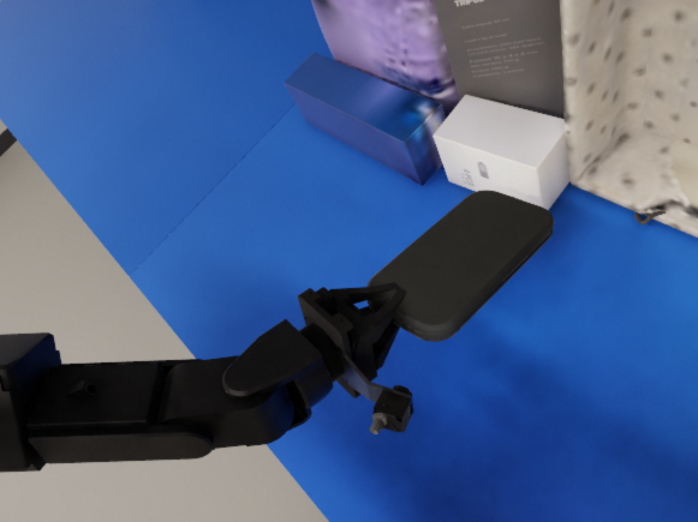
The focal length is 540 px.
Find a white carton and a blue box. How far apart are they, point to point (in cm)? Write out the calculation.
White carton: pixel (497, 151), depth ≈ 59.8 cm
Blue box: pixel (409, 129), depth ≈ 67.4 cm
Offset across the image ≈ 9.7 cm
Depth offset = 67.4 − 59.8 = 7.6 cm
Total distance = √(offset across the image² + depth offset²) = √(9.7² + 7.6²) = 12.3 cm
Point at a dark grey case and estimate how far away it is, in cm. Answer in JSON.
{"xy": [499, 246], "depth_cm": 53.8}
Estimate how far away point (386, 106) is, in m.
0.711
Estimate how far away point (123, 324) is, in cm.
199.8
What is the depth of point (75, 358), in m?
2.022
